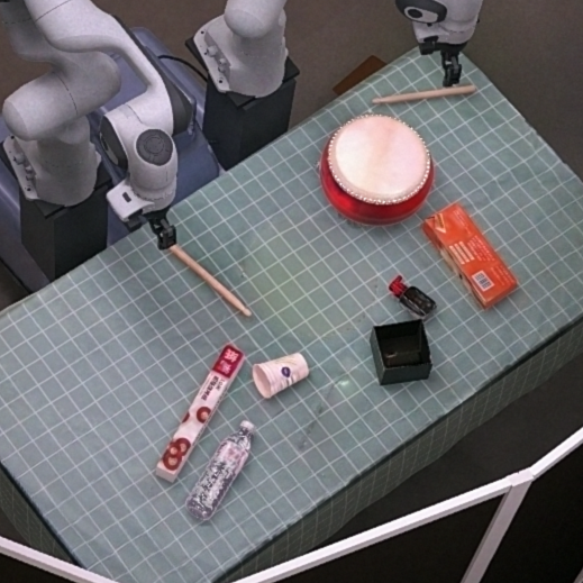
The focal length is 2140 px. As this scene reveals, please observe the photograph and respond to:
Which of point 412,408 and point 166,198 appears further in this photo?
point 412,408

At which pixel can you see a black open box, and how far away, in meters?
[400,346], 4.482 meters

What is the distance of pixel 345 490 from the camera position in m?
4.35

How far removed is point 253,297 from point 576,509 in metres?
0.95

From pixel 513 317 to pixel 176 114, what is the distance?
96.0cm

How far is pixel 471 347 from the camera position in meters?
4.50

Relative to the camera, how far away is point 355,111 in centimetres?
473.1

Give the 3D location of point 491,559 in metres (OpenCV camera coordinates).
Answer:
(0.341, 0.457, 3.648)

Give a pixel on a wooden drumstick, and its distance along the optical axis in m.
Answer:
(449, 91), 4.759 m

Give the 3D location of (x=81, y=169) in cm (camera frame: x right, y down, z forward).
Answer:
(-43.9, -25.6, 447.1)

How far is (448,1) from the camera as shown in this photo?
14.323 ft

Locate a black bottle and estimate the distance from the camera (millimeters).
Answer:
(419, 310), 4483 millimeters

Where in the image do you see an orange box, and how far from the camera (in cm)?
(470, 254), 455.1 cm

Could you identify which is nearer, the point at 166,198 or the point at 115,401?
the point at 166,198

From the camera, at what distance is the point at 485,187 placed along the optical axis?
4676 mm

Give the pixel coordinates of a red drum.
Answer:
(376, 169)

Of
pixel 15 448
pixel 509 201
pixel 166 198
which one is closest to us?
pixel 166 198

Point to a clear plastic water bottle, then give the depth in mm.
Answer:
(225, 473), 4262 mm

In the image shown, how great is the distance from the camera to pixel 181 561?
13.884ft

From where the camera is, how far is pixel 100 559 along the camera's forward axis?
13.838ft

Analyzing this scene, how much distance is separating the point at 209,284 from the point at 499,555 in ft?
3.60

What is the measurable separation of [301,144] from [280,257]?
0.29 metres

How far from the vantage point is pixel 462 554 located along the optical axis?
3519mm
